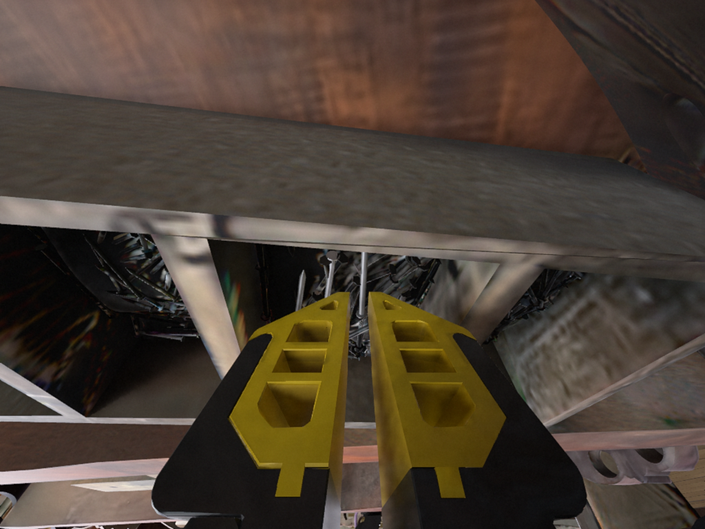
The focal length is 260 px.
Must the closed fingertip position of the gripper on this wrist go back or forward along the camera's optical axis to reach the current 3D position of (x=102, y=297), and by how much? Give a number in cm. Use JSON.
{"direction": "forward", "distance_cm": 3.1}

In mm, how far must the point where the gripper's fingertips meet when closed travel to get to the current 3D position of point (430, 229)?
46

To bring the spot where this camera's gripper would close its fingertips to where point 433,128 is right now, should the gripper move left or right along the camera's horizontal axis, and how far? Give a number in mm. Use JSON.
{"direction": "right", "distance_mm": 39}

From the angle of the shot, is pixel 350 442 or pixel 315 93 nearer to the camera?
pixel 315 93

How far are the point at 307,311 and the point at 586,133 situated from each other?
0.171m

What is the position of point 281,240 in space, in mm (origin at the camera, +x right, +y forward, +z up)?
(-18, 65, 6)

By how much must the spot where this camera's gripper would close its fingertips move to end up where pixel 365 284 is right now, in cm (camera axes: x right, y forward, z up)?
(0.3, 0.5, 0.6)

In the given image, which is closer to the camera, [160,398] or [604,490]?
[160,398]

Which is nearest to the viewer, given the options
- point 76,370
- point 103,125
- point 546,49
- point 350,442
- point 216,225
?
point 216,225

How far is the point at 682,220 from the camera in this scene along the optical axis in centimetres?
8.8

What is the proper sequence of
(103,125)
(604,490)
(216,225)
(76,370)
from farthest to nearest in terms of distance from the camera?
(604,490)
(76,370)
(103,125)
(216,225)

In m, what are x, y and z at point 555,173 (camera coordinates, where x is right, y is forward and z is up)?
(0.087, 0.110, 0.039)

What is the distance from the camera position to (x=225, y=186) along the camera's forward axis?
69mm

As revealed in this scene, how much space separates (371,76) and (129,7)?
99 millimetres

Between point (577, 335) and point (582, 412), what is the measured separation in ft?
0.370

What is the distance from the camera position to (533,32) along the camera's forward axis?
10.9cm

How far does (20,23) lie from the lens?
104 millimetres

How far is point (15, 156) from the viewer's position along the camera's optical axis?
6.7cm

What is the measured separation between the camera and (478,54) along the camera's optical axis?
4.45 inches

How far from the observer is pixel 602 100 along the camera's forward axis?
0.126m

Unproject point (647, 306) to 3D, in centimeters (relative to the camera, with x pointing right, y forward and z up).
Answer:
(13.1, 11.4, -1.9)

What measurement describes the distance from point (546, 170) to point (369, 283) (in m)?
0.092

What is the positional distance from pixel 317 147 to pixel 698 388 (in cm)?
33.7

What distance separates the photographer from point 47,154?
70mm

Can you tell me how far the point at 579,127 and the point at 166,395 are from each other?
0.903 feet

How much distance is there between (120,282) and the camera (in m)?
0.118

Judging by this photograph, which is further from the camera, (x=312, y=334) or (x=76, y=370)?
(x=76, y=370)
